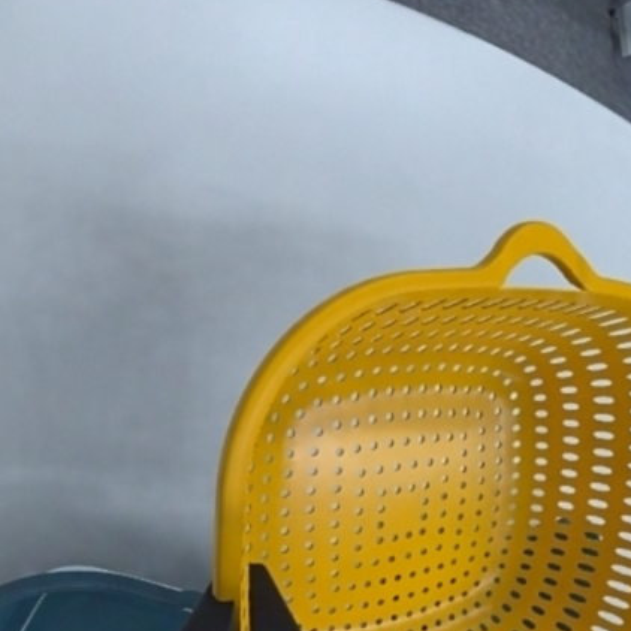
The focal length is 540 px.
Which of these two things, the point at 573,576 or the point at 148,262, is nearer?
the point at 573,576

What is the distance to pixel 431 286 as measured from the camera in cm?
9.4

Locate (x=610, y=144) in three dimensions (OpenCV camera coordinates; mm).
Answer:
(247, -142, 385)

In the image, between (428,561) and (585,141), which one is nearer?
(428,561)

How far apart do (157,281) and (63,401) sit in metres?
0.072

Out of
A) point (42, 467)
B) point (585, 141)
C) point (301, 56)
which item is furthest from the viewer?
point (585, 141)

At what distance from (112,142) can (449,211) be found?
0.193m

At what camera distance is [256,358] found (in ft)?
0.867

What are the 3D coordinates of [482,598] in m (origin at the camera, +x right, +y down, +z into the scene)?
(0.063, 0.101, 0.170)

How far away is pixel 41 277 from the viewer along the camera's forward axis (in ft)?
0.724

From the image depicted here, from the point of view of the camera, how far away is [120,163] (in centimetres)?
23.4

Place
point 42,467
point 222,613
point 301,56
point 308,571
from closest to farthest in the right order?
1. point 222,613
2. point 308,571
3. point 42,467
4. point 301,56

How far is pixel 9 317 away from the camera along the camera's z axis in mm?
215

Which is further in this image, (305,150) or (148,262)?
(305,150)

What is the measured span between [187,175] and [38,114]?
0.261ft

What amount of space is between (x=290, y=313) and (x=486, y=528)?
14.5cm

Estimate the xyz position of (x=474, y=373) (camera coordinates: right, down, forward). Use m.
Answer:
(0.051, 0.018, 0.166)

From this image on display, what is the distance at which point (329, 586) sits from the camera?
14.9 cm

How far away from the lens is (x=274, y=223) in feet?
0.875

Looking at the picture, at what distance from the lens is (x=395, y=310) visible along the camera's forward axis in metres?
0.109

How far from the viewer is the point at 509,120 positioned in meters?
0.334

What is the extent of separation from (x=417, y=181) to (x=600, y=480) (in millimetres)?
200

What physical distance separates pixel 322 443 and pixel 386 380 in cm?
2.6
